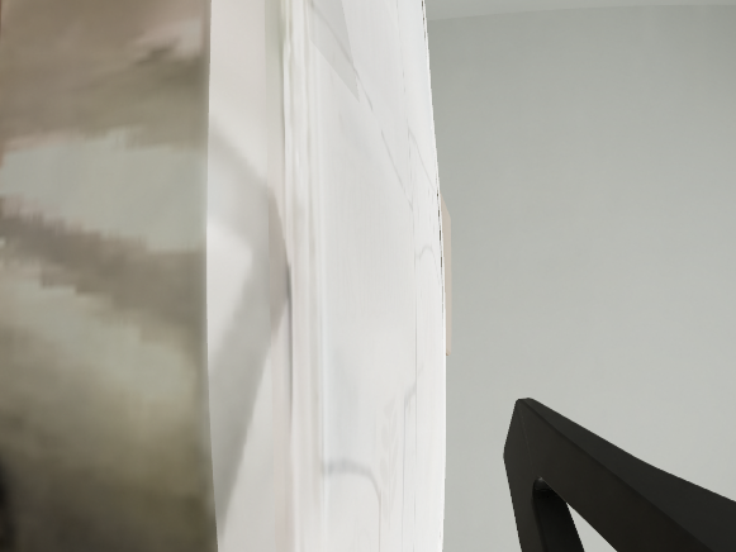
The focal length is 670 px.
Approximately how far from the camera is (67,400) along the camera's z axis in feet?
0.277

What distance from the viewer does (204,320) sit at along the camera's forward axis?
0.271 feet

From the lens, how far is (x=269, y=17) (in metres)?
0.112

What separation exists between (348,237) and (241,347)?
0.077 m

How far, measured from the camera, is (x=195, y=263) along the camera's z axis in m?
0.083

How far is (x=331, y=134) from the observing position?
0.154 metres

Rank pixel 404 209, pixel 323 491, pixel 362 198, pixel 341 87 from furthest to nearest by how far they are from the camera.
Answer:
pixel 404 209 > pixel 362 198 > pixel 341 87 > pixel 323 491

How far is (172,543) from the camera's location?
0.268ft

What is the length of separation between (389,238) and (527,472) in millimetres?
130

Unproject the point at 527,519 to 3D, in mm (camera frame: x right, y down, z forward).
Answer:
(28, 41, 109)

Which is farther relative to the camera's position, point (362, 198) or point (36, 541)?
point (362, 198)

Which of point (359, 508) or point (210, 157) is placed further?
point (359, 508)

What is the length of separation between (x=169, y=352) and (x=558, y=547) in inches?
2.74

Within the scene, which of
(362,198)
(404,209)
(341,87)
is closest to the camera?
(341,87)

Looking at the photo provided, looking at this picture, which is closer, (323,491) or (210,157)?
(210,157)

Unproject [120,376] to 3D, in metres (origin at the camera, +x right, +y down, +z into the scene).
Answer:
(-0.032, 0.013, 0.083)

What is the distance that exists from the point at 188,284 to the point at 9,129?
4.1 centimetres

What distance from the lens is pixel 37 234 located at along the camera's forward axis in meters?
0.087

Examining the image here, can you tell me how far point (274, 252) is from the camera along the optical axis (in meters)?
0.111

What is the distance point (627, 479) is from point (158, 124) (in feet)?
0.254

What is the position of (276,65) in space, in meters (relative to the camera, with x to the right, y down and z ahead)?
(-0.016, -0.038, 0.116)

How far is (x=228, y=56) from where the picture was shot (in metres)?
0.093

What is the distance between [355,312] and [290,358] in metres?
0.055
